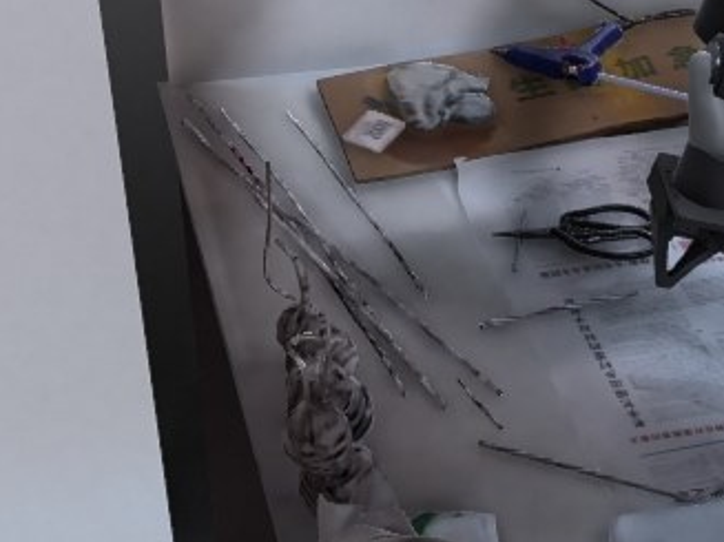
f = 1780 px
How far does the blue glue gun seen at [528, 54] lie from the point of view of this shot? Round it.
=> 6 ft.
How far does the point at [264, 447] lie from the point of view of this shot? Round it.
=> 5 ft.
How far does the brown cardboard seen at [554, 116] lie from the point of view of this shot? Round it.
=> 6 ft.
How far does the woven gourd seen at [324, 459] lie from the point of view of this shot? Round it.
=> 4 ft.
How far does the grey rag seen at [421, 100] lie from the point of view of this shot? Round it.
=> 6 ft.
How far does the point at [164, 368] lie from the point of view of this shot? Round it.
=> 9 ft.
